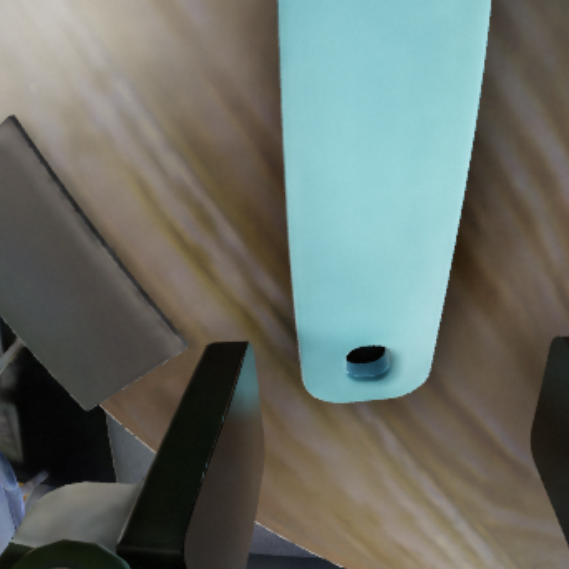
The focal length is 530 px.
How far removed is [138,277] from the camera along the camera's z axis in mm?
90

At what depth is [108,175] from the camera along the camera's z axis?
8.2 centimetres

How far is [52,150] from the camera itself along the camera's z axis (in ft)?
0.265

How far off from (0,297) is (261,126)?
57 mm

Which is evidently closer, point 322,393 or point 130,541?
point 130,541

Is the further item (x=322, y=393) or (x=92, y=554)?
(x=322, y=393)

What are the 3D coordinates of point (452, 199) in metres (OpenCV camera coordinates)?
(0.021, -0.010, 0.063)

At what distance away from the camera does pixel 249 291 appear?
90 millimetres

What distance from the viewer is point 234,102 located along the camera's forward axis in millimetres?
77

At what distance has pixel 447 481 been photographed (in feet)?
0.357

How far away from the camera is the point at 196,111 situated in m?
0.078

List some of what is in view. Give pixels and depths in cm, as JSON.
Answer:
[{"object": "teal scoop", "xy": [389, 170], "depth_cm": 6.0}]

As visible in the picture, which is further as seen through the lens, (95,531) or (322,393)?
(322,393)

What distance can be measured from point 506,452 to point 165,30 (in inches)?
4.15

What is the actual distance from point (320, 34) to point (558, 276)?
0.211 feet

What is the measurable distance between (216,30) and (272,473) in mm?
85

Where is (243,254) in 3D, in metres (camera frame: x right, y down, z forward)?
(-0.007, -0.005, 0.087)

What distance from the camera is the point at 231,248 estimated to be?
0.286 ft
